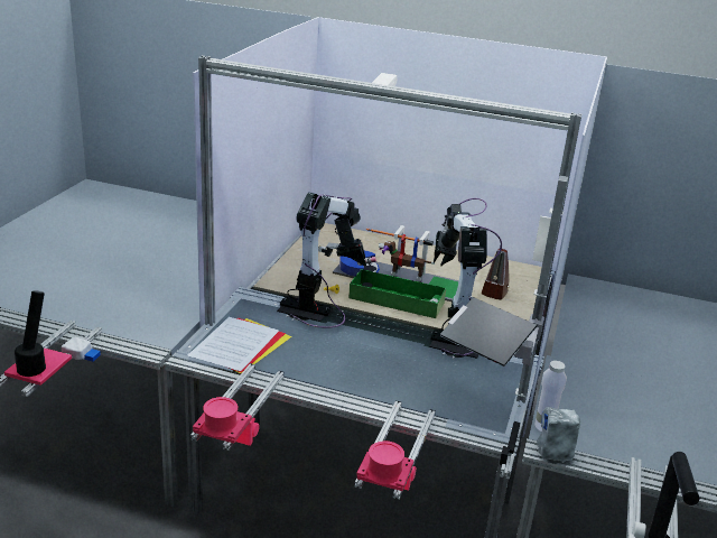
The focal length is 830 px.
Operator: i need the depth for the brown wooden metronome located at (490, 290)
I need it in m.
Robot: Around 3.41 m.
Operator: What's the end-to-end length of the long tray located at (398, 297) in m?
Robot: Around 0.38 m.
Operator: Estimate depth: the long tray located at (398, 297). I need it in m.
Robot: Around 3.26 m.
Operator: What distance is there between the brown wooden metronome located at (490, 290) and the long tray located at (398, 297) in m?
Robot: Around 0.42 m.
